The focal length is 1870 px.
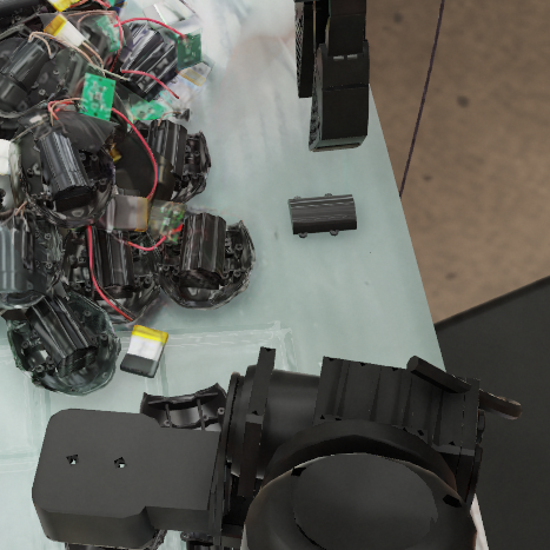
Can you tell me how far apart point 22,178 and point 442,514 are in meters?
0.483

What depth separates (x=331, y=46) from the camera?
94.0cm

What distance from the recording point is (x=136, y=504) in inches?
29.25

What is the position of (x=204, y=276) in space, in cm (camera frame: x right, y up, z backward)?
(-4.0, -0.1, -104.8)

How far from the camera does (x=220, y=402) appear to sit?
1009 mm

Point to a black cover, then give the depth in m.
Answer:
(327, 214), 1.083 m

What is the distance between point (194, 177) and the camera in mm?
1087

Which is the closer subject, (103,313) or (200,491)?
(200,491)

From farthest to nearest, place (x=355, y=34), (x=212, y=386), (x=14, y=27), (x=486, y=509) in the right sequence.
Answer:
(x=486, y=509)
(x=14, y=27)
(x=212, y=386)
(x=355, y=34)

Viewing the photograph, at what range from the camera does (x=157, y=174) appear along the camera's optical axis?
3.504 feet

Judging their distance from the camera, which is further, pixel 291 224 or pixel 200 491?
pixel 291 224

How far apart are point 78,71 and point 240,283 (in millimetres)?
153

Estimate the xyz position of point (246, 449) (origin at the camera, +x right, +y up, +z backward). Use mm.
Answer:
(-10, -64, -688)

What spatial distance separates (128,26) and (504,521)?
526mm

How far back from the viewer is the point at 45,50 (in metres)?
1.072

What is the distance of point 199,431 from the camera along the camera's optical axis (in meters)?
0.760

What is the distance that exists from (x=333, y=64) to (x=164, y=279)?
0.178 metres

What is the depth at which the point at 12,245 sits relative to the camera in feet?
3.340
